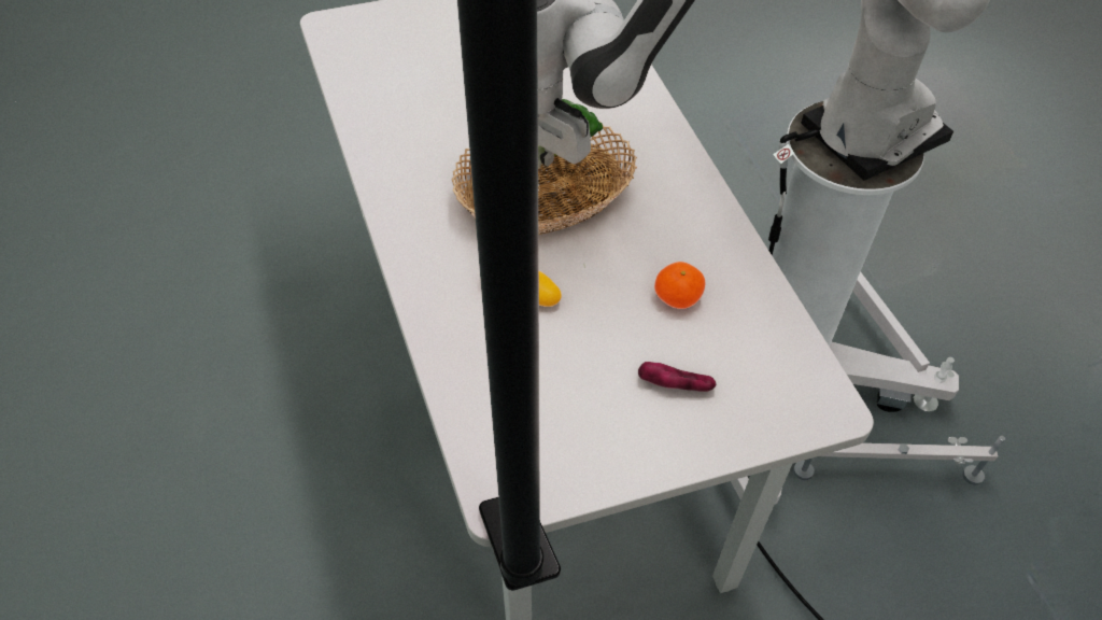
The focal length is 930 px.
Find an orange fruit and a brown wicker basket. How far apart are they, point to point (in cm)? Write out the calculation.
Orange fruit: pixel (668, 285), depth ~ 139.9 cm
Brown wicker basket: pixel (576, 183), depth ~ 158.3 cm
Offset in the image plane ~ 22.2 cm
Depth offset = 158.3 - 139.9 = 18.4 cm
Total distance = sqrt(offset in the image plane**2 + depth offset**2) = sqrt(22.2**2 + 18.4**2) = 28.8 cm
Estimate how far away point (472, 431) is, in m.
1.30
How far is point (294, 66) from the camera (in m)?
2.96
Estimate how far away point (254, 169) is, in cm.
267.5
